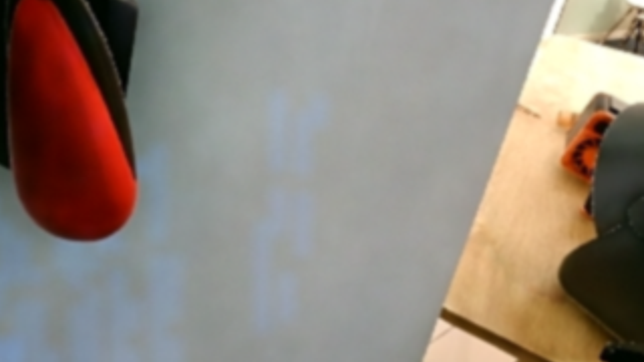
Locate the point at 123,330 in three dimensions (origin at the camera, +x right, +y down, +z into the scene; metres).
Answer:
(-0.069, 0.051, 0.186)

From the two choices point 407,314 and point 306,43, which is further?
point 407,314

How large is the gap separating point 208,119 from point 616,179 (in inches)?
12.42

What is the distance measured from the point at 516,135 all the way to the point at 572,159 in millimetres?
103

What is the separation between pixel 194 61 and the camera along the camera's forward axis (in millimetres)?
146

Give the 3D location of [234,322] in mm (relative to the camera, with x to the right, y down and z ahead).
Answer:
(-37, 59, 226)

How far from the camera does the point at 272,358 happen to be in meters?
0.263

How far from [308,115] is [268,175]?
1.08 inches

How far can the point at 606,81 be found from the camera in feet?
3.284

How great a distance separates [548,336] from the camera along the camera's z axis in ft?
1.233

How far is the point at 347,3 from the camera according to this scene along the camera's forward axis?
6.71 inches

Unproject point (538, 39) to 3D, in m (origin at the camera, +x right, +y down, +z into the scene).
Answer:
(0.122, -0.081, 0.273)

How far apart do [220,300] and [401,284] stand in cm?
13.9

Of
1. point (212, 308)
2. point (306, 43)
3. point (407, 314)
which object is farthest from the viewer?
point (407, 314)

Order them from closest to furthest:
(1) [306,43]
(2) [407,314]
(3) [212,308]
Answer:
(1) [306,43]
(3) [212,308]
(2) [407,314]

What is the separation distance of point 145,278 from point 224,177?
0.142 feet

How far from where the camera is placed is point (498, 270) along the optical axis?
429mm

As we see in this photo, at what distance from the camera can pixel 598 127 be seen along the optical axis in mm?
559

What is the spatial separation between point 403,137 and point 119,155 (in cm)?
16.0

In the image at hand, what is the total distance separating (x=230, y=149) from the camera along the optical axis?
6.80 inches

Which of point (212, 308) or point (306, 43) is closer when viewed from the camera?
point (306, 43)

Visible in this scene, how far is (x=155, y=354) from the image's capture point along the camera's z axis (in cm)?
20.4
